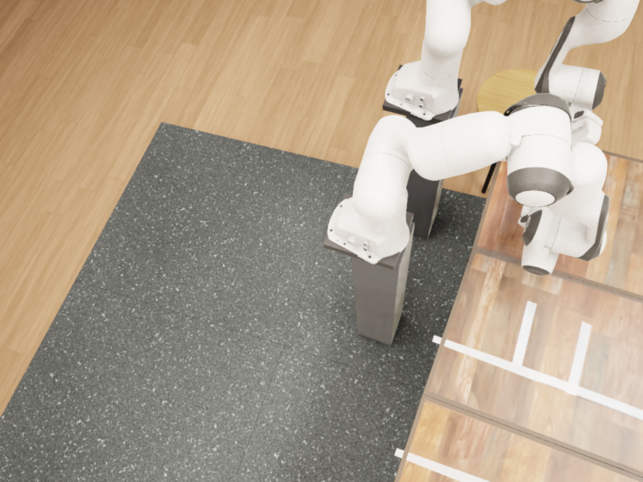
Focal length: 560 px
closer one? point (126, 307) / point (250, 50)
point (126, 307)
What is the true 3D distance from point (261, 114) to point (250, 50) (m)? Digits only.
0.44
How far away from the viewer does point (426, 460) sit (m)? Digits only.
1.41
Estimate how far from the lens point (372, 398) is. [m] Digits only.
2.16
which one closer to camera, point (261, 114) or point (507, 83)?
point (507, 83)
